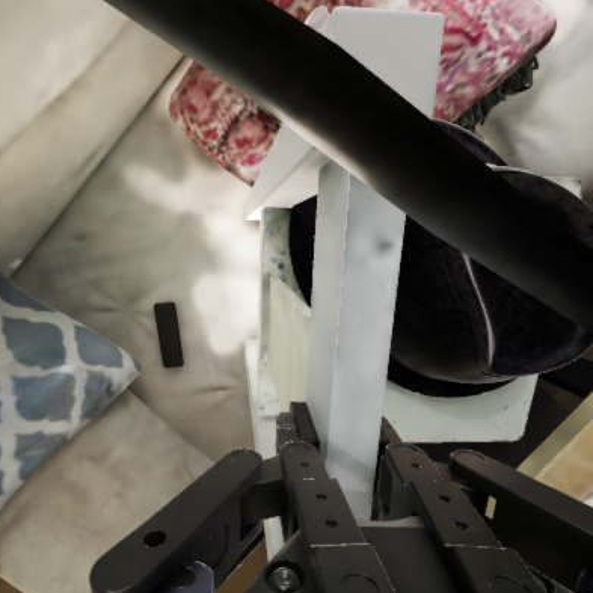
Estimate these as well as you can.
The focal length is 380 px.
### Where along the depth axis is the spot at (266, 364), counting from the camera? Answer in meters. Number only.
0.365

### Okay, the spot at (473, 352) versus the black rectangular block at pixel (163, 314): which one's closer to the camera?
spot at (473, 352)

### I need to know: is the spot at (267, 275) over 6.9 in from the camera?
Yes.

